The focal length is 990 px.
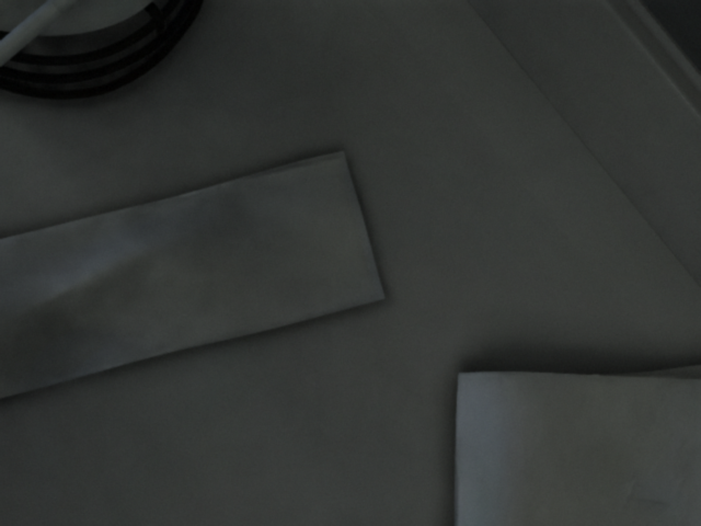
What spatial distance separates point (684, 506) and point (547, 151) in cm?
21.0

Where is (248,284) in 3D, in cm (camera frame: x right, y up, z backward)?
(-5.4, -1.1, -52.2)

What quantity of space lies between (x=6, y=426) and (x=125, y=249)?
107 millimetres

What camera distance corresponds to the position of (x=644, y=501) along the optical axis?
0.536 m

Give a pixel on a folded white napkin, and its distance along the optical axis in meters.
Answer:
(202, 263), 0.516 meters

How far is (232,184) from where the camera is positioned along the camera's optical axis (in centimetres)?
53.4

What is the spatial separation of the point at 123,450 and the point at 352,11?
27.4cm

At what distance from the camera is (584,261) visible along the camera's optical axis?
565 millimetres

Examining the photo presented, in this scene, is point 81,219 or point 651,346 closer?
point 81,219

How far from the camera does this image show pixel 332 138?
55.3 cm

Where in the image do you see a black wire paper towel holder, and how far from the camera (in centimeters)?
[159, 27], 51.6 centimeters

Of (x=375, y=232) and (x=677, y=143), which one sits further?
(x=375, y=232)

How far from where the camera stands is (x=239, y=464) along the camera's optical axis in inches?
20.26

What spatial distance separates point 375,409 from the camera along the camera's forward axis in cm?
53.1

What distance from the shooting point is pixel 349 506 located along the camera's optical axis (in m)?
0.520

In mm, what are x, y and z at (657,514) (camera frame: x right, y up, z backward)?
(166, -136, -537)

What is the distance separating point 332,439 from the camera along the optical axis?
52.5 cm

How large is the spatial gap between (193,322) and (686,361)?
0.278m

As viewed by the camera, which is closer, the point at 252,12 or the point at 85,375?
the point at 85,375

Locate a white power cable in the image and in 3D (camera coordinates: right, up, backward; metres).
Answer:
(7, 48), at (-0.146, 0.091, -0.422)
